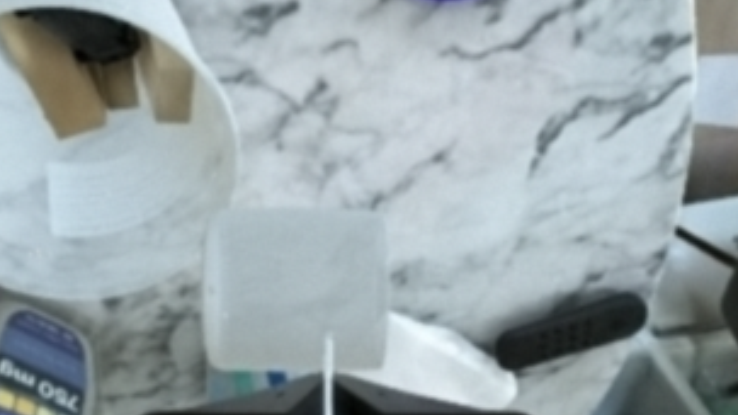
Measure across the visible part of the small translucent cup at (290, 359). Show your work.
Real size: about 4.7 cm
Endpoints: (208, 359), (385, 359)
Size in pixels = 385 - 208 = 177 px
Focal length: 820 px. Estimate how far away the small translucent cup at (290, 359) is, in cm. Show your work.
Depth = focal length * real size / size in pixels = 820 * 4.7 / 177 = 21.8 cm
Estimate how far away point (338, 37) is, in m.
0.411
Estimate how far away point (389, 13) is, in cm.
40.8
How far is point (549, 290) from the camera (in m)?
0.562
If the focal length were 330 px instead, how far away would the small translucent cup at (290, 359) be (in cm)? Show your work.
Depth = focal length * real size / size in pixels = 330 * 4.7 / 177 = 8.8 cm
